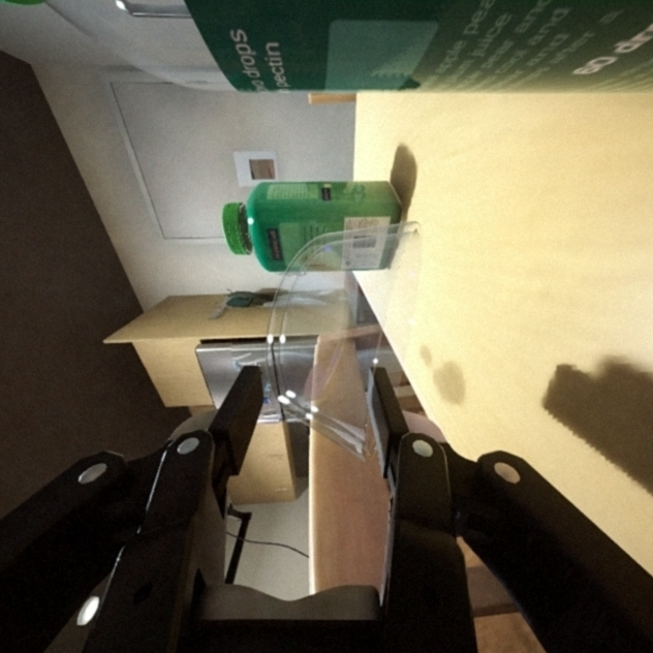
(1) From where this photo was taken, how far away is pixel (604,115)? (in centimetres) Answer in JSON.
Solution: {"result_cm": 7}
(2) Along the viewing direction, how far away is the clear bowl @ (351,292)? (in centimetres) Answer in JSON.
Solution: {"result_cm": 10}
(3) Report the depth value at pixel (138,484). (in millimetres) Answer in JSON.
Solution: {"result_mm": 59}
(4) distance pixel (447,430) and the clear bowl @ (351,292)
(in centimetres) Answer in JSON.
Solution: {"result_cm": 14}
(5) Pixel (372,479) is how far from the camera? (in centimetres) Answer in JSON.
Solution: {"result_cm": 25}
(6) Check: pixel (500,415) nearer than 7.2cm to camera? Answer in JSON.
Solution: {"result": false}
